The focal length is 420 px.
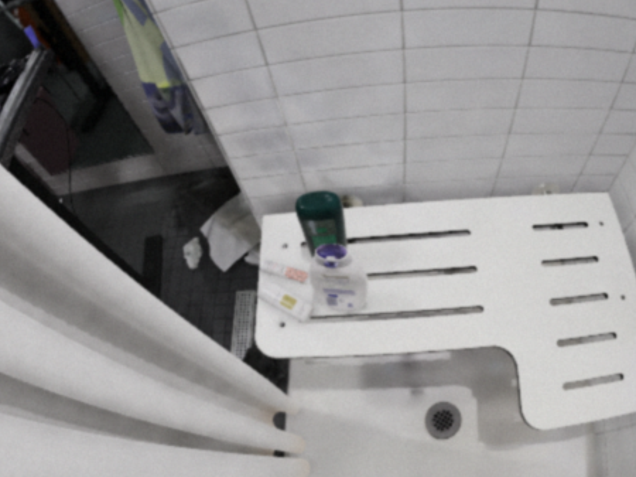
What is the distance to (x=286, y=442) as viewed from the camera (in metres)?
0.881

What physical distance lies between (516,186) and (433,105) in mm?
358

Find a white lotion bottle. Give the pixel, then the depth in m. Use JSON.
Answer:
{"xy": [344, 282], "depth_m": 0.750}

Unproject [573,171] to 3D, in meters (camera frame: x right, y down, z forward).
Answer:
(0.626, -0.164, 0.891)

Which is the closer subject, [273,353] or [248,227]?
[273,353]

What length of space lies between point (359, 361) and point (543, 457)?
2.181 feet

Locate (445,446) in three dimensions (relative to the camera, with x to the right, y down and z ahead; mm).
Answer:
(393, 604, 1102)

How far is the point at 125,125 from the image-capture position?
1.518 m

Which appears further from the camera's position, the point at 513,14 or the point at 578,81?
the point at 578,81

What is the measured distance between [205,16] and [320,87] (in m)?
0.235

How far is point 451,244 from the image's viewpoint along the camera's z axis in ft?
2.911

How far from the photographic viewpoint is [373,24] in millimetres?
599

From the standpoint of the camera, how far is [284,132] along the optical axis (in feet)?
2.656

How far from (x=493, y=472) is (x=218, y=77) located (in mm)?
1237

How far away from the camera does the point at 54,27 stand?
108.0 centimetres

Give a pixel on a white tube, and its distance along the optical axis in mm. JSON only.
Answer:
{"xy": [286, 302], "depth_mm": 848}

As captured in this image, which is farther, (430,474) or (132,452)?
(430,474)

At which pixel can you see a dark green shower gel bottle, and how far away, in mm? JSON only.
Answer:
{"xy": [318, 215], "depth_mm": 717}

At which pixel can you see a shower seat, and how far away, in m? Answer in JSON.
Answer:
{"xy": [520, 286], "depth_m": 0.816}

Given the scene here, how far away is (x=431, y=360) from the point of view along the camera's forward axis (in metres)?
1.238

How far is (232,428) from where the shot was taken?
55.7 cm
